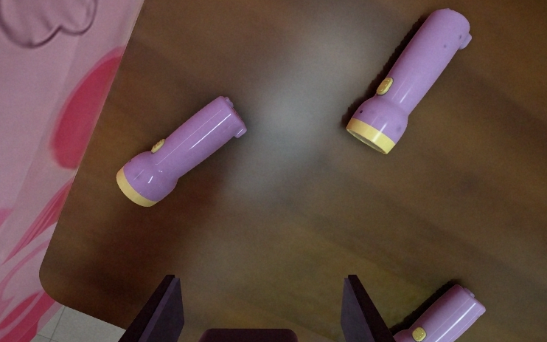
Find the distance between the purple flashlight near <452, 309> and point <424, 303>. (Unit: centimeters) Approximately 3.5 centimeters.
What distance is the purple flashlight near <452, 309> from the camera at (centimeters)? Approximately 29.3 centimeters.
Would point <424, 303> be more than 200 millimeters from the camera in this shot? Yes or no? Yes.
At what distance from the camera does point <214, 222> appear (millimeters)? Approximately 287 millimeters.
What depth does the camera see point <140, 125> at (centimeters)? Approximately 25.6 centimeters.
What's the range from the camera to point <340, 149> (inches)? Approximately 10.5 inches.
